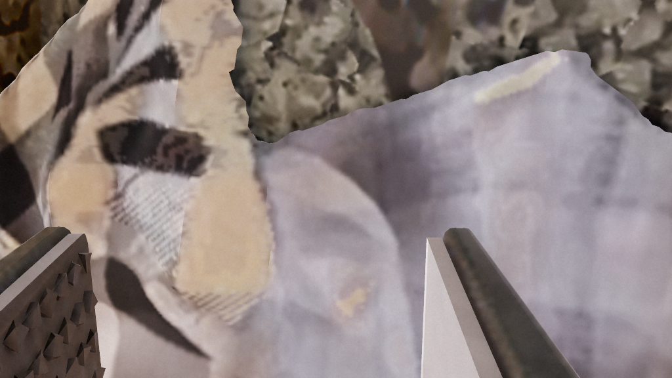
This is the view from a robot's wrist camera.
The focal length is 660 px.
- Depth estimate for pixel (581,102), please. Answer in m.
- 0.139 m
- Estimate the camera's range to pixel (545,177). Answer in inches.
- 5.6 in
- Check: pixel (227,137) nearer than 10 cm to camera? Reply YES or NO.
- NO
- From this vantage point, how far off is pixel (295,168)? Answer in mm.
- 155 mm
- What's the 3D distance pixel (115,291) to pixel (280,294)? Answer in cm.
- 4.3 cm
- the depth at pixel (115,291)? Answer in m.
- 0.170 m
